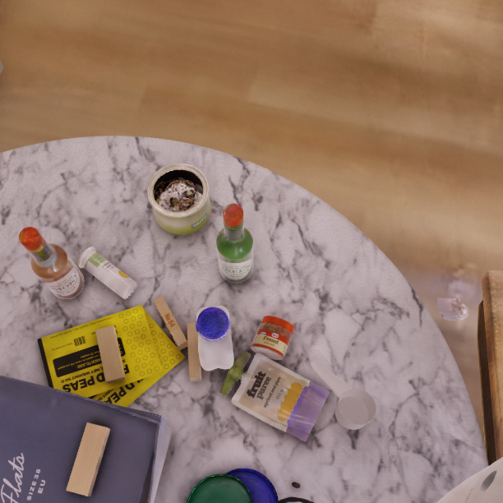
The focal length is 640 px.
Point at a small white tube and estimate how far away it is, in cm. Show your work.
Position in the image: (103, 275)
Endpoints: (88, 258), (132, 292)
Apparent span = √((132 − 88)² + (292 − 258)²) = 56 px
True span ≈ 7.8 cm
Depth = focal length × true span ÷ apparent span = 640 × 7.8 ÷ 56 = 89.1 cm
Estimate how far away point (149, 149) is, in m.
1.01
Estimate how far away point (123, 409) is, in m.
0.75
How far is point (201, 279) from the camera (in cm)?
92.8
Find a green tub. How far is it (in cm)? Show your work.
Position in the image: (173, 177)
Endpoints: (175, 163), (182, 234)
Apparent span = √((182 − 175)² + (234 − 163)²) = 71 px
True span ≈ 10.4 cm
Depth = focal length × true span ÷ apparent span = 640 × 10.4 ÷ 71 = 93.7 cm
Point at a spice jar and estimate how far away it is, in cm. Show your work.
Position in the image: (276, 337)
Endpoints: (255, 334), (287, 347)
Apparent span = √((287 − 255)² + (347 − 334)²) = 35 px
True span ≈ 4.5 cm
Depth = focal length × true span ÷ apparent span = 640 × 4.5 ÷ 35 = 82.3 cm
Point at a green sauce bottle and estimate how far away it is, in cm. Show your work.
Position in the image: (227, 246)
Endpoints: (217, 251), (253, 251)
Apparent span = 253 − 217 = 36 px
True span ≈ 4.8 cm
Depth = focal length × true span ÷ apparent span = 640 × 4.8 ÷ 36 = 85.3 cm
